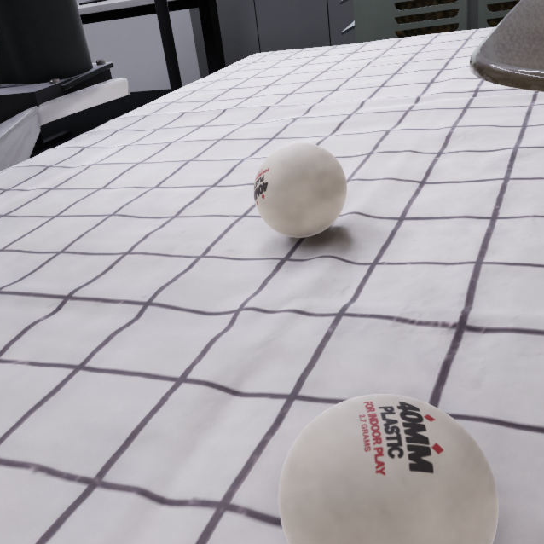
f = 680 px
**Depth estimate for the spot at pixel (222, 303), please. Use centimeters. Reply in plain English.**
Approximately 26.1 cm.

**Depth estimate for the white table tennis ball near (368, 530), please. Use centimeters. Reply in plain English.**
Approximately 10.8 cm.

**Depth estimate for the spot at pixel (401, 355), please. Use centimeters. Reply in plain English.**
Approximately 20.9 cm.

